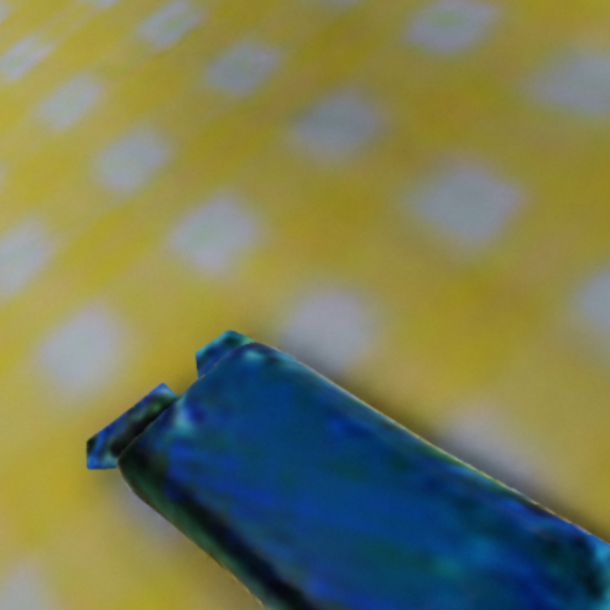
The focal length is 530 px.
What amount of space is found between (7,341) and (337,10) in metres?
0.16

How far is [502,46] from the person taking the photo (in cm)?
17.2

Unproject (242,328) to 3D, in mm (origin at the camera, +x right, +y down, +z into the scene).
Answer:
(-17, 7, 147)

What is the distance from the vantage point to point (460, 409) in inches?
4.58

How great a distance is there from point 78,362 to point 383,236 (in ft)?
0.32

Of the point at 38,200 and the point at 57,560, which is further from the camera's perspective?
the point at 38,200

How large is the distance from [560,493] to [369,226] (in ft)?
0.28

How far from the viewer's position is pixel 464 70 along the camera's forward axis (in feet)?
0.56

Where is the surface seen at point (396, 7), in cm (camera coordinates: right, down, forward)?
(3.3, -10.4, 19.8)

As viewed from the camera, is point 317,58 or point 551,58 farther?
point 317,58

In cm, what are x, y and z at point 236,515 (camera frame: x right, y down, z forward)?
(-1.3, 4.1, 9.9)

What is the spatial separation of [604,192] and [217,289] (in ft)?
0.35

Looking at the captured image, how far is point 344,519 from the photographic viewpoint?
3.62 inches

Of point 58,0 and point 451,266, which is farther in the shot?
point 58,0

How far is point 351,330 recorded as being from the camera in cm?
13.6

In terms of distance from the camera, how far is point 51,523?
0.13m

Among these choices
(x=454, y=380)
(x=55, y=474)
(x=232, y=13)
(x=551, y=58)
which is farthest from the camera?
(x=232, y=13)

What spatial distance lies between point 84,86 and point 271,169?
10.9 centimetres

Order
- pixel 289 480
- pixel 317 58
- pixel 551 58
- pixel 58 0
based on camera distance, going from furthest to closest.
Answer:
pixel 58 0, pixel 317 58, pixel 551 58, pixel 289 480

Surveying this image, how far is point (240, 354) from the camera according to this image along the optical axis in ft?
0.39

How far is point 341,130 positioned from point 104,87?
4.39 inches

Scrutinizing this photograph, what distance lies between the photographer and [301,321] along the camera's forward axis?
0.466 feet

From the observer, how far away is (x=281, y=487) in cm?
9.9
